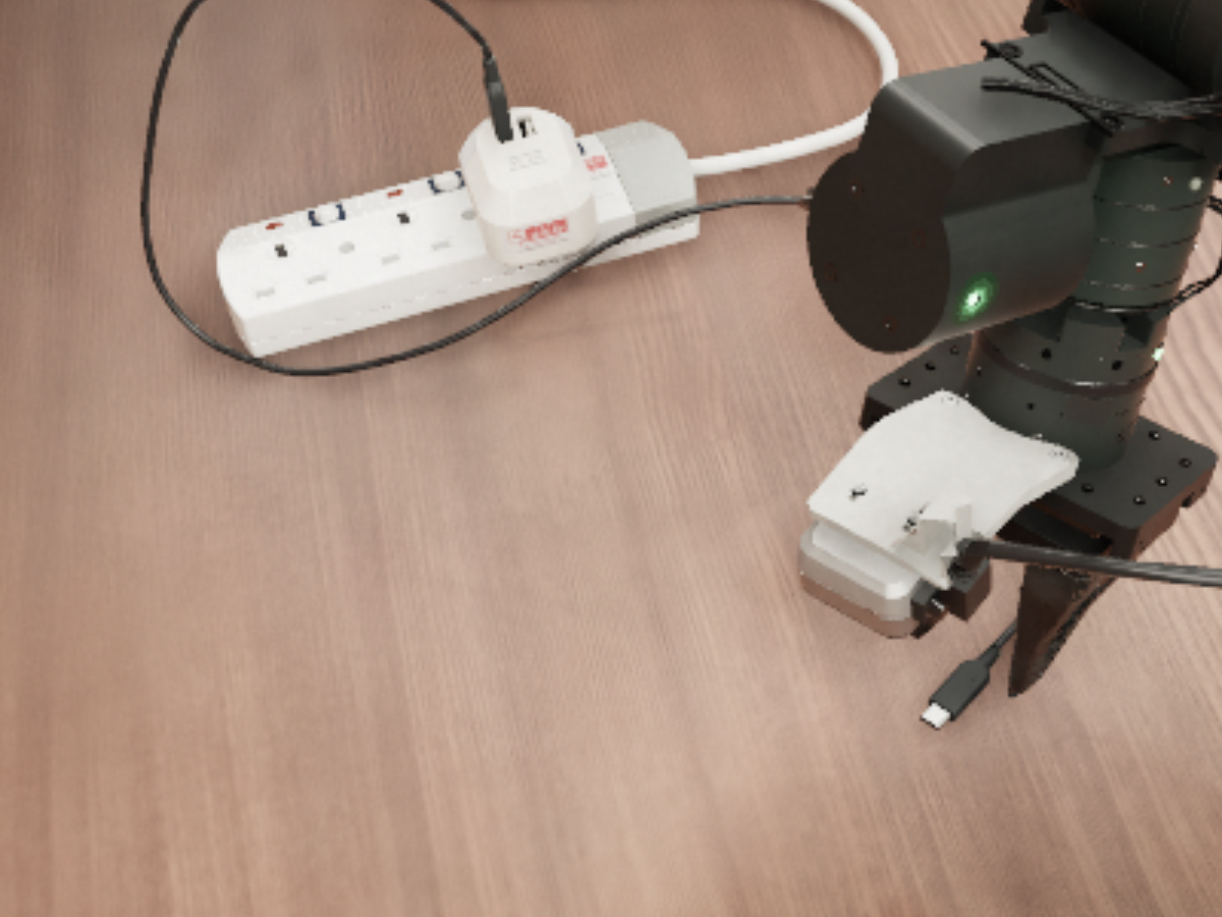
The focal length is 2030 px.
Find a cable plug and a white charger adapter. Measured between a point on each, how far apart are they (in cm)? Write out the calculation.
Cable plug: at (973, 673), depth: about 73.3 cm
White charger adapter: at (554, 187), depth: about 83.3 cm
Offset across the image: about 24.9 cm
Depth offset = 83.3 - 73.3 = 10.0 cm
Total distance = sqrt(offset across the image^2 + depth offset^2) = sqrt(24.9^2 + 10.0^2) = 26.8 cm
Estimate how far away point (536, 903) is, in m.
0.70
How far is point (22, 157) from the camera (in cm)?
96.1
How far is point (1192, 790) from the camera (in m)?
0.70
